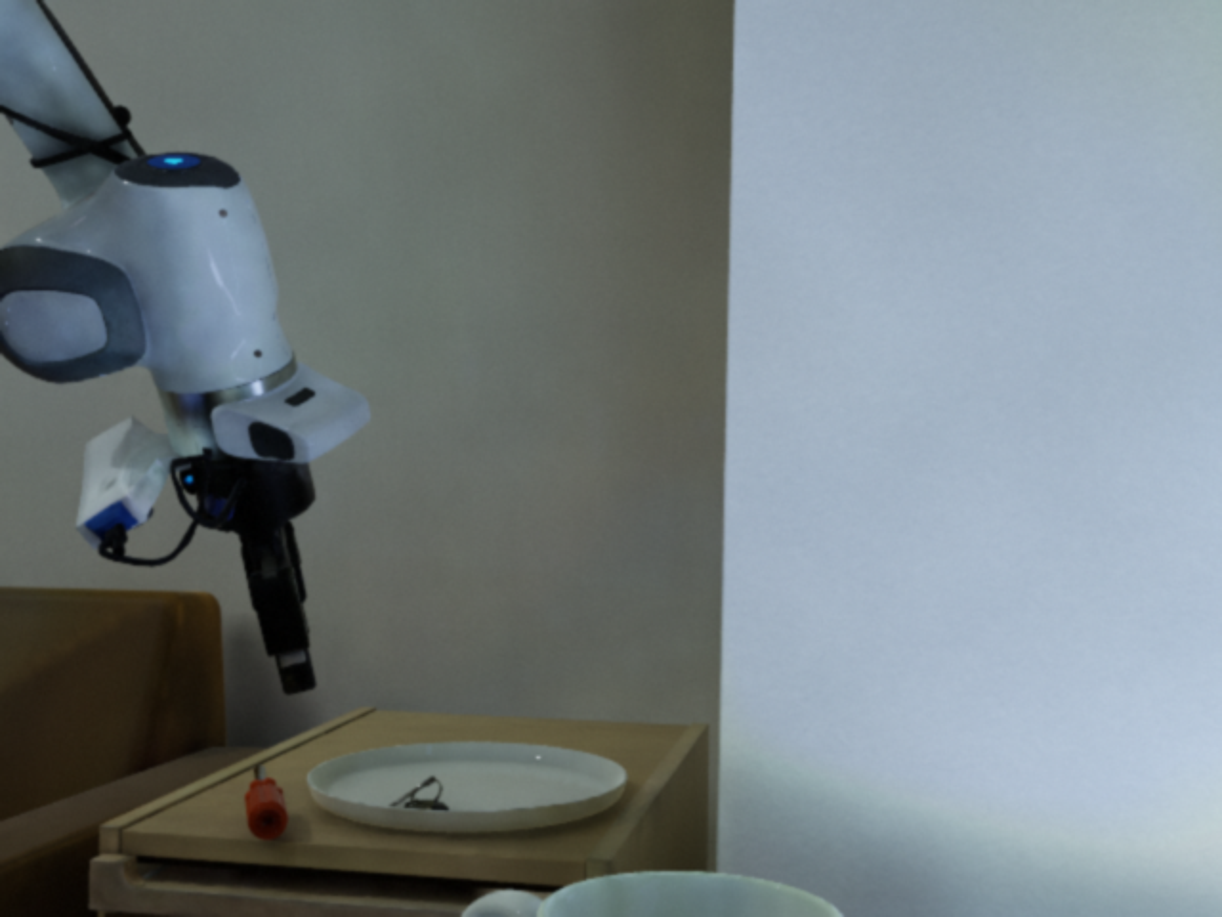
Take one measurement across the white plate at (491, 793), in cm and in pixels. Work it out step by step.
Actual size ≈ 26.0 cm
Opposite edges: (309, 786), (624, 786)
Apparent size = 624 - 309 = 315 px
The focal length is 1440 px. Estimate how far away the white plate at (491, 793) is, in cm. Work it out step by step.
Distance = focal length × actual size / apparent size = 1440 × 26.0 / 315 = 118.9 cm
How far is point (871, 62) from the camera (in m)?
0.758
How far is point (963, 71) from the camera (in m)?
0.749
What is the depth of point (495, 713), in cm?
178.1
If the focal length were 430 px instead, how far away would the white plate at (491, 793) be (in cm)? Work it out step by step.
Distance = focal length × actual size / apparent size = 430 × 26.0 / 315 = 35.5 cm
